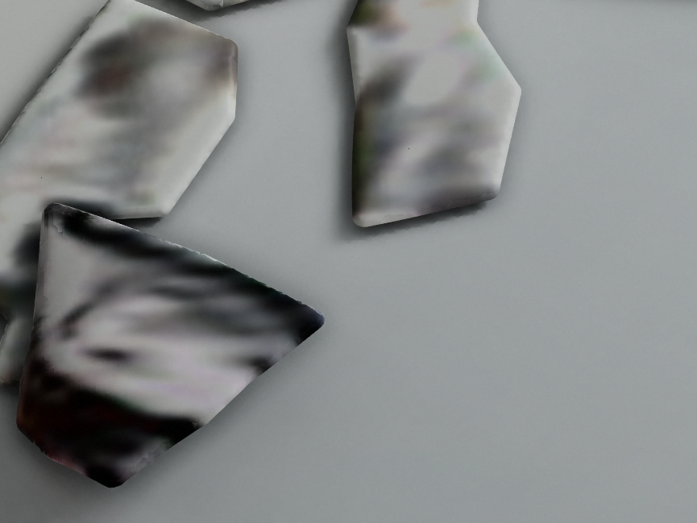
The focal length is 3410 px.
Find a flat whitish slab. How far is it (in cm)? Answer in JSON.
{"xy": [99, 98], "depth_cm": 121.8}
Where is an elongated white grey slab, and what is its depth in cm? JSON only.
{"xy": [400, 65], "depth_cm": 121.9}
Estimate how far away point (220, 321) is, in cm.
115.8
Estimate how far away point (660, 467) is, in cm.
114.9
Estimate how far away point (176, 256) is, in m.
1.18
